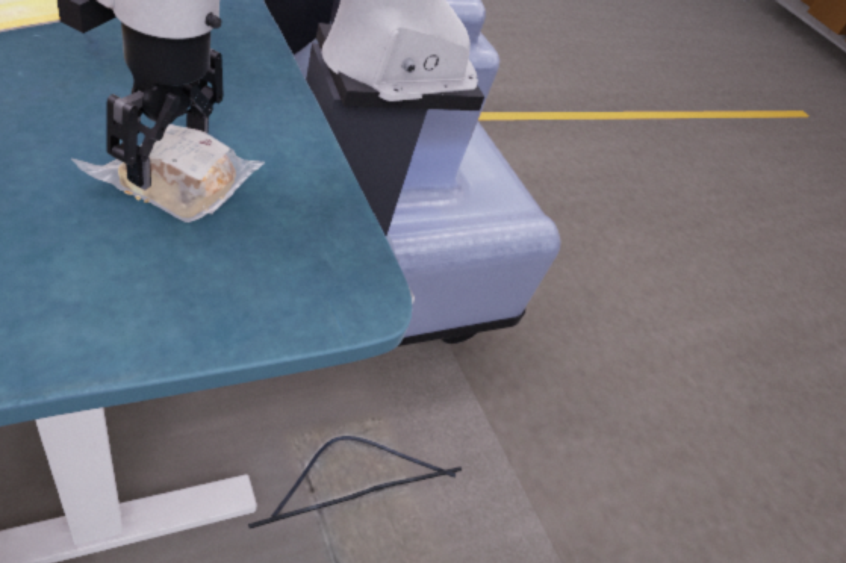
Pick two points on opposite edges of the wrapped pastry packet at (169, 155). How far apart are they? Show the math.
Actual span ≈ 8.7 cm
Opposite edges: (147, 202), (184, 127)
Span in pixels = √((184 − 147)² + (202 − 127)²) = 84 px
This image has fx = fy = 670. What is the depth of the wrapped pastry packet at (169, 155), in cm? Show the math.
Depth = focal length × actual span / span in pixels = 670 × 8.7 / 84 = 69.4 cm
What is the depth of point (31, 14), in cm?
84.7
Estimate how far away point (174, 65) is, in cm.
57.3
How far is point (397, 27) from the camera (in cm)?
83.1
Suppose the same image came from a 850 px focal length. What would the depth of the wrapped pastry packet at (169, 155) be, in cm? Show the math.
Depth = focal length × actual span / span in pixels = 850 × 8.7 / 84 = 88.0 cm
